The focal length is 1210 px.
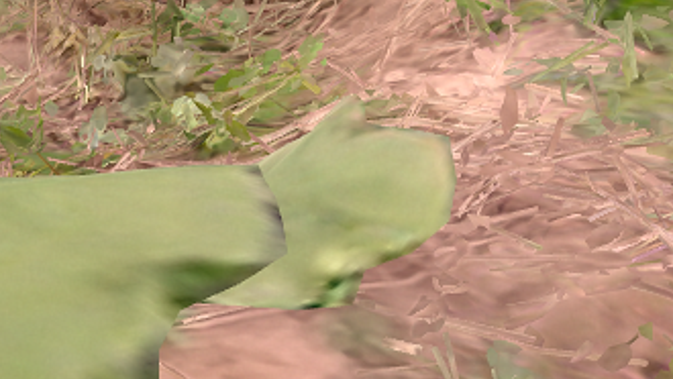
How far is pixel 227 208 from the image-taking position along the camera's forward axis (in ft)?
0.734

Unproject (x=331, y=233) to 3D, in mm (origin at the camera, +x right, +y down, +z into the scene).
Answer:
(-2, 13, 349)

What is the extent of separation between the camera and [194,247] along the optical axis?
0.690 feet

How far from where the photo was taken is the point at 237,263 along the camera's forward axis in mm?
209

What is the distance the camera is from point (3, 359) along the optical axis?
0.182 m

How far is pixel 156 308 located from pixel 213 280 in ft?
0.041

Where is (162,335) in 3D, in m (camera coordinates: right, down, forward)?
(-0.028, 0.023, 0.191)

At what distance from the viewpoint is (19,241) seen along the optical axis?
0.669ft

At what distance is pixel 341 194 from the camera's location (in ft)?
1.165

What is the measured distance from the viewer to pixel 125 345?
0.618ft

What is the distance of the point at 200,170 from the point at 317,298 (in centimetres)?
9.7

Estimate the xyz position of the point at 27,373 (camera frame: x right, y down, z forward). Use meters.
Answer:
(-0.047, 0.028, 0.181)

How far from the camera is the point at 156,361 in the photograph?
0.187 meters

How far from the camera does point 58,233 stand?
0.207m
